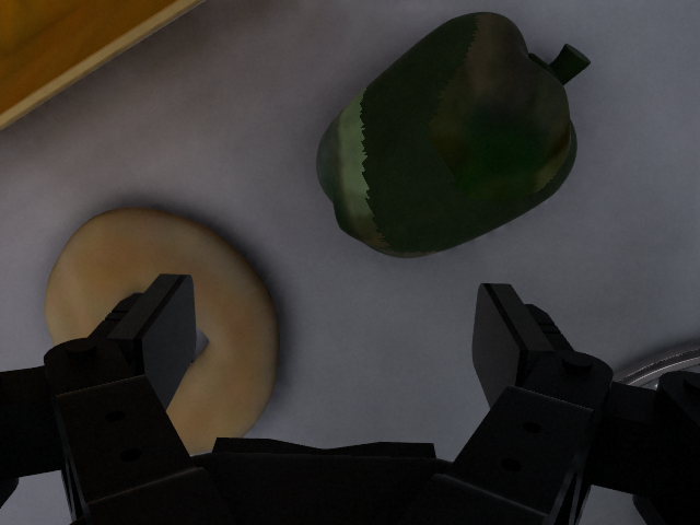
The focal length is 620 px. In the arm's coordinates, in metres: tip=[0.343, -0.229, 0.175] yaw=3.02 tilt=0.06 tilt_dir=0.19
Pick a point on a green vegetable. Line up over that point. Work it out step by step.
Green vegetable: pixel (400, 137)
Where the gripper would land: (355, 210)
Offset right in the picture ≈ 0.014 m
Offset up in the picture ≈ 0.038 m
Picture right, in the arm's axes = (cos(yaw), sin(yaw)) = (cos(3.02), sin(3.02)) = (-0.993, 0.121)
Picture up, in the arm's axes = (-sin(yaw), cos(yaw)) = (-0.121, -0.993)
Move = offset right × picture right + offset up × picture up = 0.014 × (-0.993, 0.121) + 0.038 × (-0.121, -0.993) = (-0.018, -0.036) m
New position = tip + move = (0.343, -0.229) + (-0.018, -0.036) = (0.325, -0.265) m
Length of the move = √((-0.018)² + (-0.036)²) = 0.040 m
Lined up before the move (within 0.02 m)? 0.040 ≥ 0.02, so no
